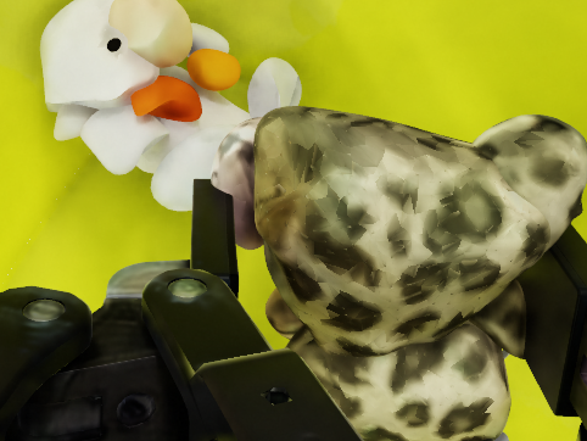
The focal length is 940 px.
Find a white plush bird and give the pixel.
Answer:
(129, 40)

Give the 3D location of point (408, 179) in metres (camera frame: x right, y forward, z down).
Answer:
(0.017, 0.140, -0.006)

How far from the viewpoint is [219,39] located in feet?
0.683

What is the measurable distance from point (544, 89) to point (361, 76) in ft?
0.138

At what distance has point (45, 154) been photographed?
0.722 feet

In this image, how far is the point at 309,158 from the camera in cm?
14.5

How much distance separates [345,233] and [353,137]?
1.5 cm

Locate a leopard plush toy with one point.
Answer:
(426, 314)

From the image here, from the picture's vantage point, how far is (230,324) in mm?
118

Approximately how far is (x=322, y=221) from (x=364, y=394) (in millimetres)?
34

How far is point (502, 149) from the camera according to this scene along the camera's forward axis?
14.5 centimetres

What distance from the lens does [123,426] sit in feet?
0.406

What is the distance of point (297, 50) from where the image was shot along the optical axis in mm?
225

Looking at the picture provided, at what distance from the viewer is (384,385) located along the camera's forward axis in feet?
0.518

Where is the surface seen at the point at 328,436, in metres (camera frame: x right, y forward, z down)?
(0.003, 0.094, 0.021)
